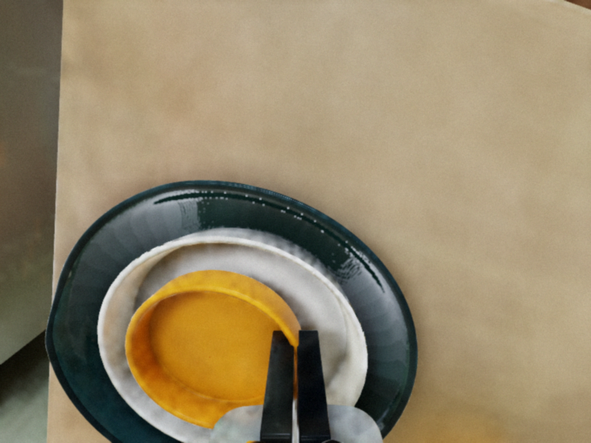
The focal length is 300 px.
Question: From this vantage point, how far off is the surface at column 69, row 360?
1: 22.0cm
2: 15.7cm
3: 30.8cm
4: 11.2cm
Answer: 4

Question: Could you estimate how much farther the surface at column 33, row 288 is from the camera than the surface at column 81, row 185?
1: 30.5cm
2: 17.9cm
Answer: 1

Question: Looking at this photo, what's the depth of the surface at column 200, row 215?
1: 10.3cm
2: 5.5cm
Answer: 1

